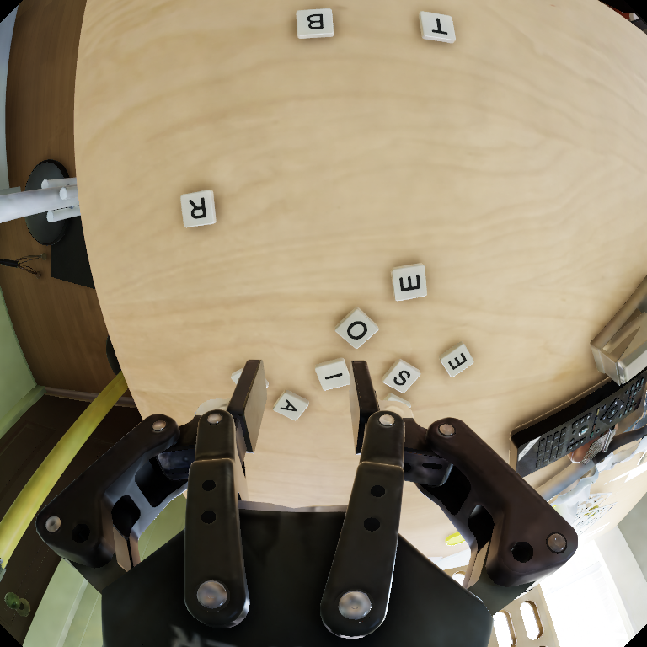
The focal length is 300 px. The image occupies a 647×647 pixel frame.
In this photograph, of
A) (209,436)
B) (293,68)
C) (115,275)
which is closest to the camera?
(209,436)

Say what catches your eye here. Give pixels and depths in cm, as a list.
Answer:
- letter tile (293,409): 19.7 cm
- yellow pole (42,475): 46.7 cm
- remote control (542,433): 18.3 cm

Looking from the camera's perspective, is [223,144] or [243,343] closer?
[223,144]

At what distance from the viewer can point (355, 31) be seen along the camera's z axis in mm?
106

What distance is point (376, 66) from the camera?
11.5 centimetres

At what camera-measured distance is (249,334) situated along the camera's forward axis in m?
0.180

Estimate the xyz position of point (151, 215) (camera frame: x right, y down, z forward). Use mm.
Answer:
(-100, -63, 149)

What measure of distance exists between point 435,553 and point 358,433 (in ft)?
1.241

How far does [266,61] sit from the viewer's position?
11.5cm

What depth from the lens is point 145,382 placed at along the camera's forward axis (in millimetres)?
199

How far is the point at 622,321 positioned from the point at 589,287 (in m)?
0.051

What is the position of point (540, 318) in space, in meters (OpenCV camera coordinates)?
(0.148, -0.003, 0.171)

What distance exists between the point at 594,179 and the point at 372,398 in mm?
204

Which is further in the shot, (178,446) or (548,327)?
(548,327)

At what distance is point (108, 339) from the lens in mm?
1007

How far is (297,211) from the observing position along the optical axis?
15.0cm

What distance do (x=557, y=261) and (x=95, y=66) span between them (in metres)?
0.327

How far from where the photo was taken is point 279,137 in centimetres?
13.3
